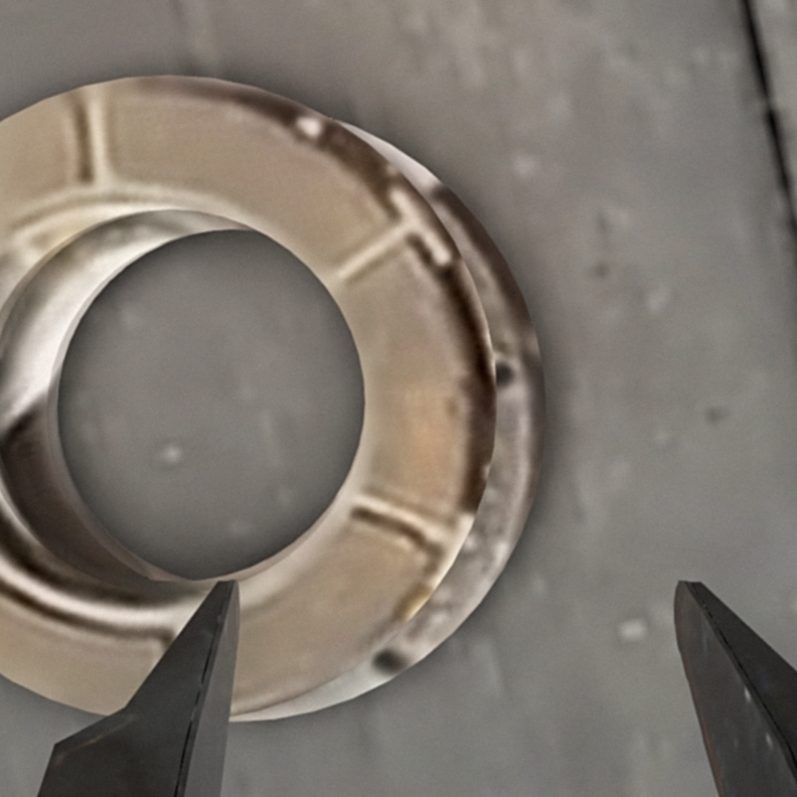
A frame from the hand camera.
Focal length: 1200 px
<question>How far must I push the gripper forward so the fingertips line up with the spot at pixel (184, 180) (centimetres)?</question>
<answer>6.6 cm</answer>
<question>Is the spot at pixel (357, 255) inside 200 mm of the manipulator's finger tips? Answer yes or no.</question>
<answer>yes</answer>
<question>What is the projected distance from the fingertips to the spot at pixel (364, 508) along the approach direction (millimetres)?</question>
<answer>49 mm</answer>
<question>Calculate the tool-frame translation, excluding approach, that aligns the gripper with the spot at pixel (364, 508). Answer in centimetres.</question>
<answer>left: 1.1 cm and down: 2.0 cm</answer>
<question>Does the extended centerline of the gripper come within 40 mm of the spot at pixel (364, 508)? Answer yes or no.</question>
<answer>yes</answer>
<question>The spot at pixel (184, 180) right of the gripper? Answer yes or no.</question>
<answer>no</answer>
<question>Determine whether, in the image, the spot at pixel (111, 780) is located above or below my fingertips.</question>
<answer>below</answer>
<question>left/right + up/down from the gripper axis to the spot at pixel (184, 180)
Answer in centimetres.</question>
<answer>left: 3.9 cm and up: 2.9 cm</answer>
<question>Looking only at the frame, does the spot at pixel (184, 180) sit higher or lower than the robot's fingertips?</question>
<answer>higher</answer>
